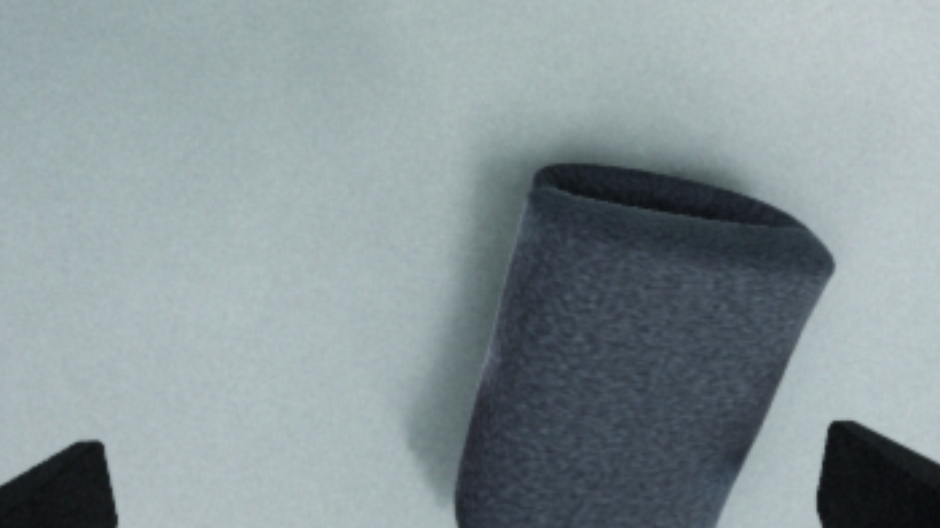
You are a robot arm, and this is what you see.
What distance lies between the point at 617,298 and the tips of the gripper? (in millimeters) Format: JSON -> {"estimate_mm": 105}
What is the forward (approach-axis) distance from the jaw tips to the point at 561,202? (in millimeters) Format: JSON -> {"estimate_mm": 104}
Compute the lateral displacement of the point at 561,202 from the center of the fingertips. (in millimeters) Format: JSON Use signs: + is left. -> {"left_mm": -25}
